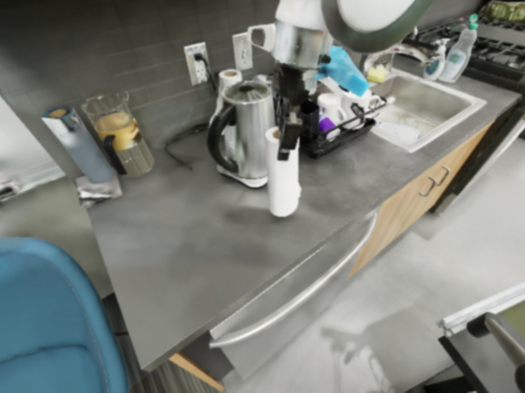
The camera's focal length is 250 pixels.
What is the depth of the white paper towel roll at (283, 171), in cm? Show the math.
Actual size ≈ 6.4 cm
Opposite edges: (267, 171), (297, 171)
Size in pixels = 297 - 267 = 30 px
Distance = focal length · actual size / size in pixels = 250 · 6.4 / 30 = 53.3 cm
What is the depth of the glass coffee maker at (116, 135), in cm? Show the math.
Actual size ≈ 10.4 cm
Opposite edges: (103, 143), (137, 124)
Size in pixels = √((137 - 103)² + (143 - 124)²) = 39 px
Distance = focal length · actual size / size in pixels = 250 · 10.4 / 39 = 66.7 cm
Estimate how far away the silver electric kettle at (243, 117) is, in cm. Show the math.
Actual size ≈ 23.9 cm
Opposite edges: (233, 174), (250, 80)
Size in pixels = √((250 - 233)² + (174 - 80)²) = 96 px
Distance = focal length · actual size / size in pixels = 250 · 23.9 / 96 = 62.2 cm
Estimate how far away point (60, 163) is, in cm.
70.6
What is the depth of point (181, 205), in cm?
67.2
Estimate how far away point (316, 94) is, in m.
0.803
